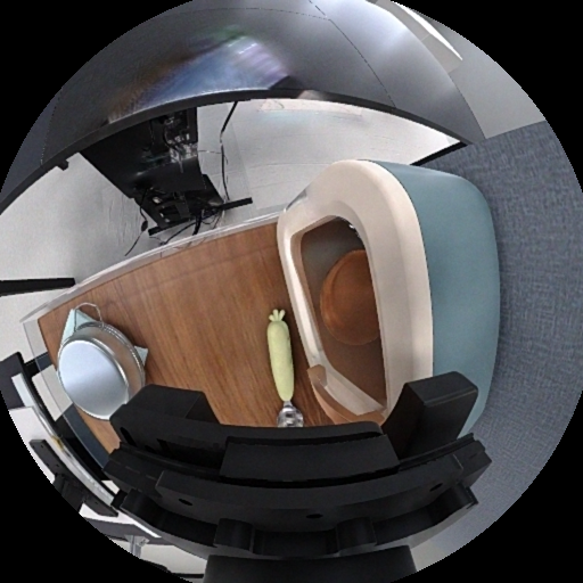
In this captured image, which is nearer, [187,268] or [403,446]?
[403,446]

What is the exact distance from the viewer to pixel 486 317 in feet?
0.28

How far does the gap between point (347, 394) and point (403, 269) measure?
122 millimetres

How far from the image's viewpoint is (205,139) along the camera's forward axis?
745 mm

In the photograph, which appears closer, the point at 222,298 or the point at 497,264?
the point at 497,264

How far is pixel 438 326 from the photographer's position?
0.223 ft

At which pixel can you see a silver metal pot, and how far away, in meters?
(104, 350), 0.119 meters

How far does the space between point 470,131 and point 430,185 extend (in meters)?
0.54

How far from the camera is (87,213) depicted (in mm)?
596

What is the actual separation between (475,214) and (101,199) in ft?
3.79

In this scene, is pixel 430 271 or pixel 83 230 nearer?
pixel 430 271

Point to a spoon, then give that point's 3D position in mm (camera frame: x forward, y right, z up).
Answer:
(280, 333), at (191, -10, -38)

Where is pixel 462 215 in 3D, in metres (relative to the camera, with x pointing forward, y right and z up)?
(0.072, 0.080, 0.035)

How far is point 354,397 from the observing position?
0.14 metres

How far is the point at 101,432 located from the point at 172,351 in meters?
0.17

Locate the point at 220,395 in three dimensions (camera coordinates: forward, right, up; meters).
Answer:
(0.193, -0.074, -0.108)

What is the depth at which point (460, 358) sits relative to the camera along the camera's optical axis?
0.256 ft

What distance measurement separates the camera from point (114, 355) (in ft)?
0.41

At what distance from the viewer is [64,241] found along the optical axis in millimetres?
560
